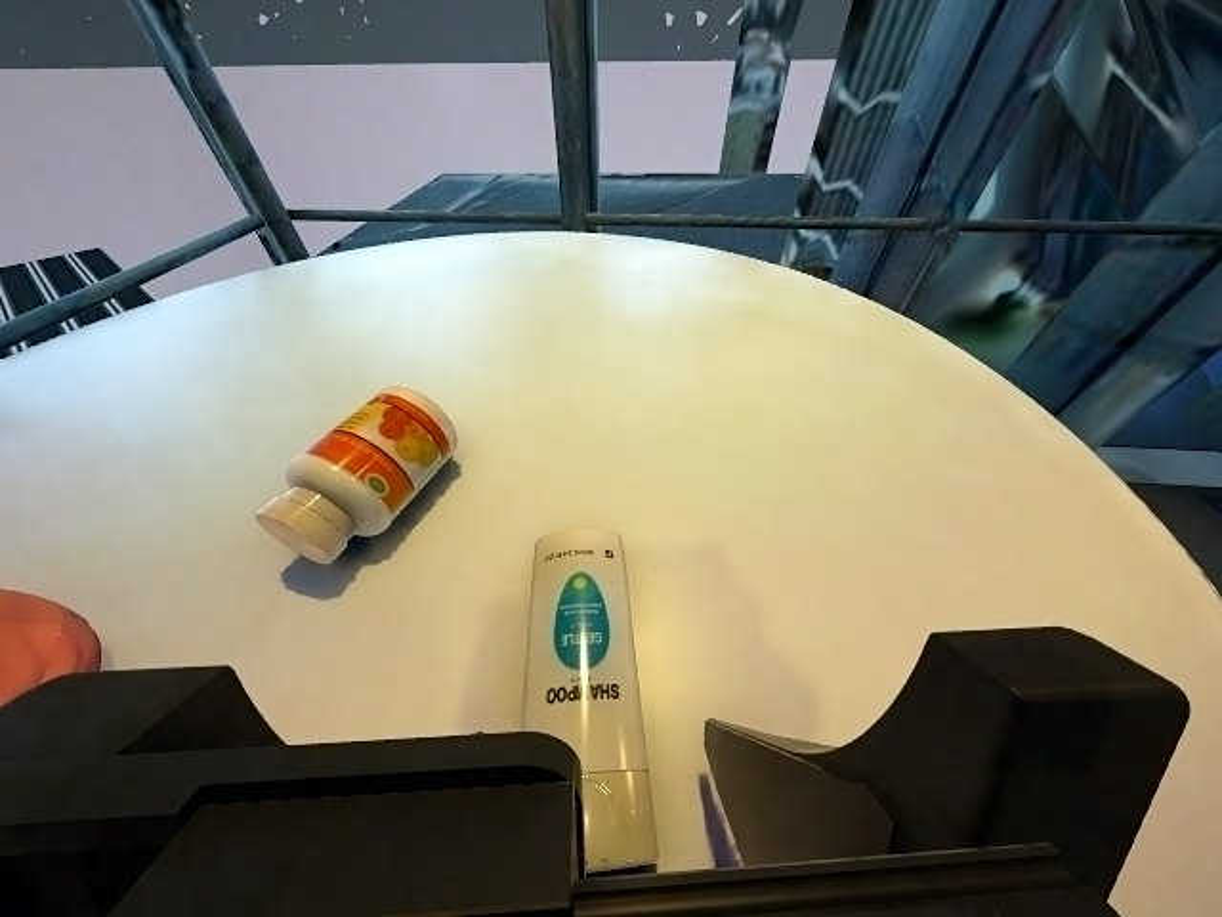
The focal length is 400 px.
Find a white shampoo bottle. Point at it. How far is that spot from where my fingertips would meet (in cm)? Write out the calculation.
Where the fingertips would meet: at (597, 736), depth ≈ 13.6 cm
White shampoo bottle: at (564, 618), depth ≈ 16.5 cm
Ahead = object depth - fingertip depth = 16.5 - 13.6 = 2.9 cm
Right of the fingertips ≈ -1.5 cm
Down from the fingertips ≈ -2.9 cm
Total distance = sqrt(ahead^2 + right^2 + down^2) = sqrt(2.9^2 + (-1.5)^2 + (-2.9)^2) = 4.4 cm
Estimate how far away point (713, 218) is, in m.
1.124
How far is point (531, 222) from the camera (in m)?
1.162
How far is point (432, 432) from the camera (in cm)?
23.2
